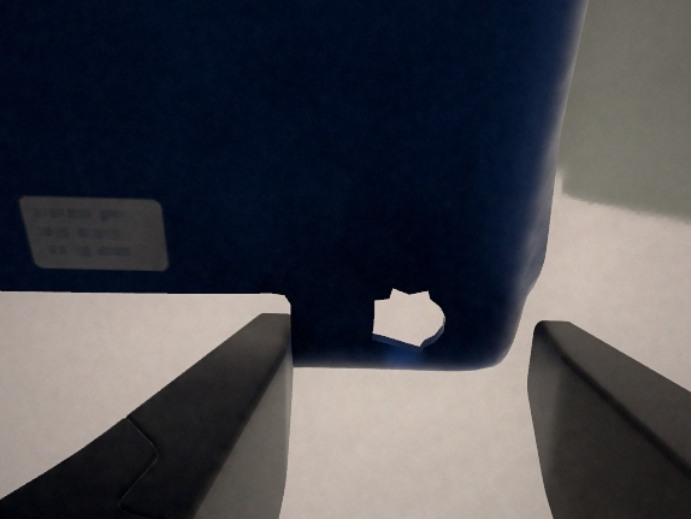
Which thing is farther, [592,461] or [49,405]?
[49,405]

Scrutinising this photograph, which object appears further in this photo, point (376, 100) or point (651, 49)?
point (651, 49)

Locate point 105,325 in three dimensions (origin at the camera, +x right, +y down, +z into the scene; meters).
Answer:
(-0.045, 0.012, 0.166)

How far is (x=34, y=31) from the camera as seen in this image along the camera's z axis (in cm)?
8.1

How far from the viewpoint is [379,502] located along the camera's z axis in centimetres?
18.8

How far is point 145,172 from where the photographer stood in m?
0.090

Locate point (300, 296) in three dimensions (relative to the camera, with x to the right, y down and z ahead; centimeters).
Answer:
(-0.5, 0.4, 10.1)

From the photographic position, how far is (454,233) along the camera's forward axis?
95 millimetres

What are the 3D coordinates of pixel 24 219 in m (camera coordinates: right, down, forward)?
(-0.034, -0.004, 0.094)

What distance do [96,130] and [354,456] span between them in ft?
0.365

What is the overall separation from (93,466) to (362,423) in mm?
112

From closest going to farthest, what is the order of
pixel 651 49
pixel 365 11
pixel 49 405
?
pixel 365 11 → pixel 651 49 → pixel 49 405

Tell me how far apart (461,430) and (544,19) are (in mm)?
111

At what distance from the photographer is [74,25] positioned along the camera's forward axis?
80mm

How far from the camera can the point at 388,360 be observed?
109 mm

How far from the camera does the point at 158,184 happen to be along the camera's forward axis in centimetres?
9.1

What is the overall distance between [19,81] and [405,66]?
0.120 ft

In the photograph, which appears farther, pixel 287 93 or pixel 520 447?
pixel 520 447

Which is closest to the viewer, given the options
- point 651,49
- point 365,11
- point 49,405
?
point 365,11

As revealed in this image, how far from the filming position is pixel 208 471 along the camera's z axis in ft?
0.224

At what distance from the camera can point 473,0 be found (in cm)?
7.9

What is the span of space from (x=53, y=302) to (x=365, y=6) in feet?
0.347

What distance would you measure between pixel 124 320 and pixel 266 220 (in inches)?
3.13
